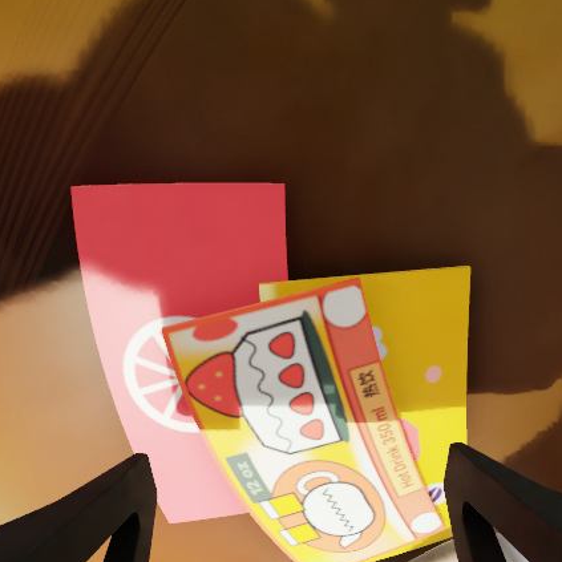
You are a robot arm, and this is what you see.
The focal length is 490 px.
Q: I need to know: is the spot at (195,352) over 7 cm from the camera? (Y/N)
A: Y.
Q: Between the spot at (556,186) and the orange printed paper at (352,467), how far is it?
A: 10 cm.
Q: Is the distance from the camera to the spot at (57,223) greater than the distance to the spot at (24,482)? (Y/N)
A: N.
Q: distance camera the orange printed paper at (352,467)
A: 15 cm.
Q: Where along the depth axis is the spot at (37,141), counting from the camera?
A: 12 cm.
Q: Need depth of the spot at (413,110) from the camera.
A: 12 cm.
